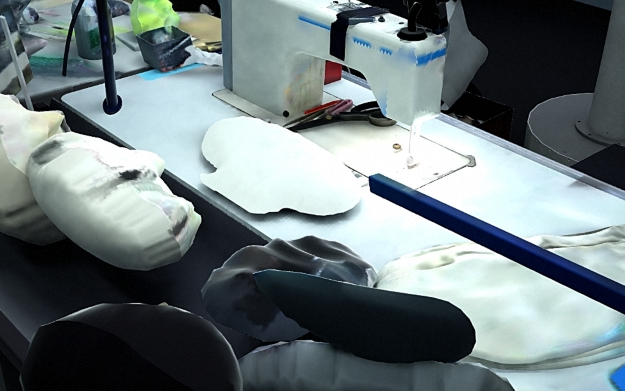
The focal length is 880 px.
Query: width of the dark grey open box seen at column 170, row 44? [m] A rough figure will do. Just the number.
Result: 0.1
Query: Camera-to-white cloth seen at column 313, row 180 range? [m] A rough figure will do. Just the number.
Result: 1.3
